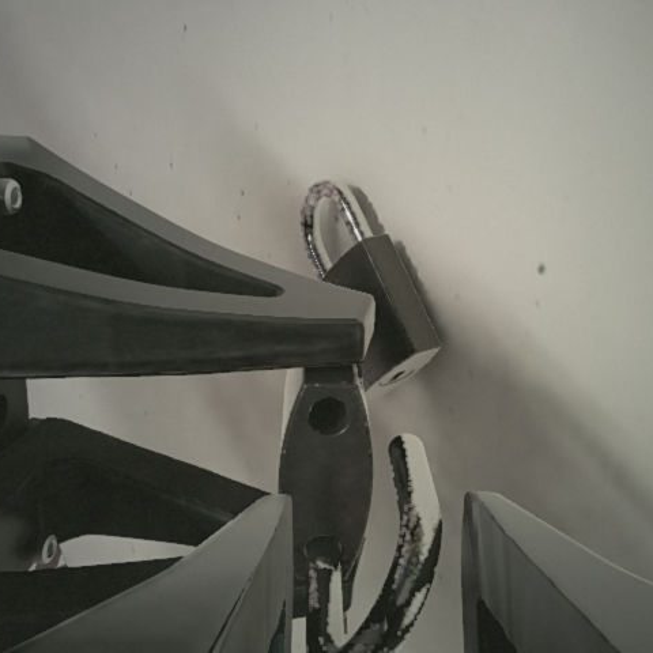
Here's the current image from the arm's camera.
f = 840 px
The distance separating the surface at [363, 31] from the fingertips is 123 millimeters.
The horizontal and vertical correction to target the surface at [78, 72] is 123 millimeters left and 39 millimeters up.
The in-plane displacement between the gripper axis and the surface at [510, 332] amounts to 28 millimeters right and 4 millimeters up.
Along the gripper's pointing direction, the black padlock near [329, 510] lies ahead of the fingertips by 11 millimeters.
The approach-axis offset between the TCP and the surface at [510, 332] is 66 millimeters.
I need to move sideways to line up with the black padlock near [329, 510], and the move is 7 millimeters left.
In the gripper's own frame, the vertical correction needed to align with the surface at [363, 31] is 60 millimeters up.
